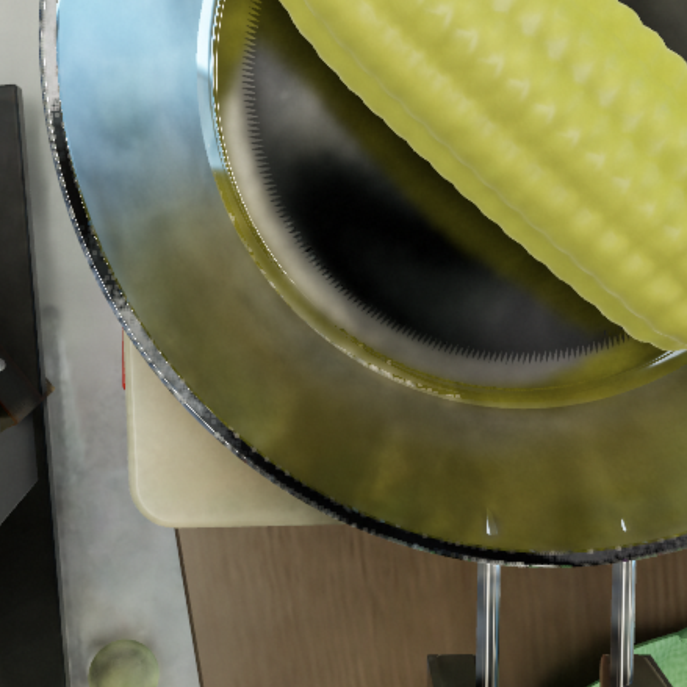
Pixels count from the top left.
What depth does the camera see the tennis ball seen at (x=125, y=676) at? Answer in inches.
37.1

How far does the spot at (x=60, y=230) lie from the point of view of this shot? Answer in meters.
0.946

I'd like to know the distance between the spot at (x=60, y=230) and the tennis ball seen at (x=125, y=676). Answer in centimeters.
40.8

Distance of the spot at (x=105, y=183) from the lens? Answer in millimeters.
135

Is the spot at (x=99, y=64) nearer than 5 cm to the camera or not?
nope

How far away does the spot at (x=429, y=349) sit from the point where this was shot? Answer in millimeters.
161

